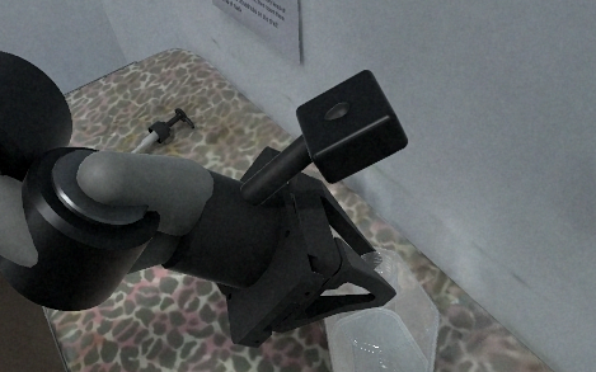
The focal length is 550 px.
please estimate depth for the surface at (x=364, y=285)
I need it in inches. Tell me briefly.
Somewhere near 12.4 in.
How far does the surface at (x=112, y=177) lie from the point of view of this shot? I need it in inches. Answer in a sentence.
It's about 8.2 in away.
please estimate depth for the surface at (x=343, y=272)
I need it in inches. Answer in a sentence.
It's 11.2 in away.
